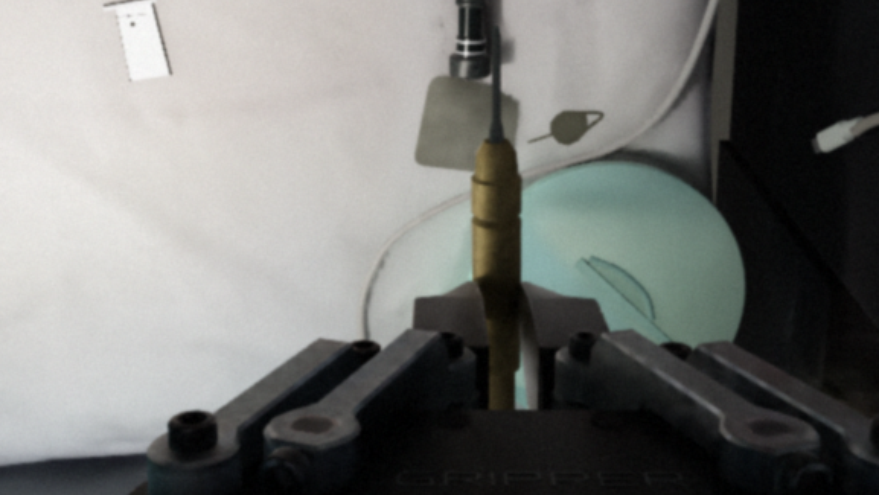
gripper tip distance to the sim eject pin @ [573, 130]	21.9 centimetres
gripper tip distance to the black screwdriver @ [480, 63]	19.8 centimetres
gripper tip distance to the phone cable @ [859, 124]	24.7 centimetres
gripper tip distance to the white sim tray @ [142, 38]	25.3 centimetres
